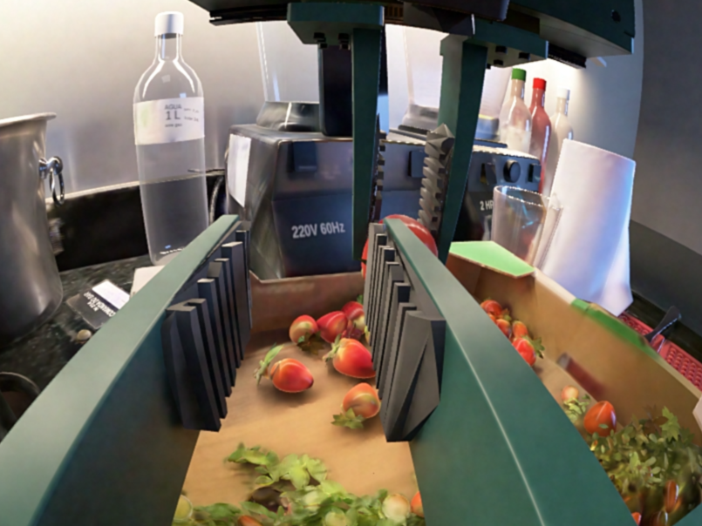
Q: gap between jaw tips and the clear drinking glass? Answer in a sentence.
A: The gap from the gripper tips to the clear drinking glass is around 290 millimetres.
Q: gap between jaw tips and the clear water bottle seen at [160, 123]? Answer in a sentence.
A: The gap from the gripper tips to the clear water bottle seen at [160, 123] is around 318 millimetres.
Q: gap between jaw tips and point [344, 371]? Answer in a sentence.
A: The gap from the gripper tips to point [344, 371] is around 168 millimetres.
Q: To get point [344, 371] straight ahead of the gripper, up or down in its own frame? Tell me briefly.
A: Go down.
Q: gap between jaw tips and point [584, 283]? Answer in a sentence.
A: The gap from the gripper tips to point [584, 283] is around 338 millimetres.
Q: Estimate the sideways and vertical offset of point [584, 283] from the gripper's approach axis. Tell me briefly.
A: You'd move 275 millimetres right and 93 millimetres down.
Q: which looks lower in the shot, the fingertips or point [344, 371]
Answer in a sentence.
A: Point [344, 371] is lower in the shot.
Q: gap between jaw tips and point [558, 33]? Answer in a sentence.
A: The gap from the gripper tips to point [558, 33] is around 115 millimetres.
